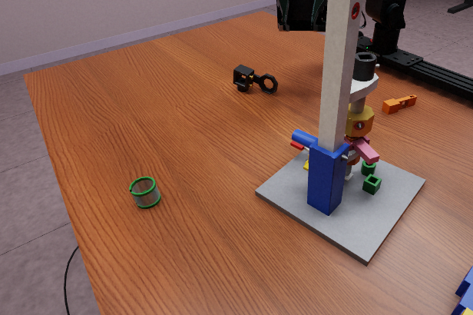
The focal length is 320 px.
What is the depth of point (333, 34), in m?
0.313
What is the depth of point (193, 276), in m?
0.415
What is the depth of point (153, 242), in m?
0.457
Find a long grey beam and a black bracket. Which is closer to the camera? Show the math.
Long grey beam: at (337, 57), depth: about 32.4 cm
Black bracket: at (240, 84), depth: about 74.9 cm
Compare the depths: 32.4 < 74.9
Closer to the camera: long grey beam
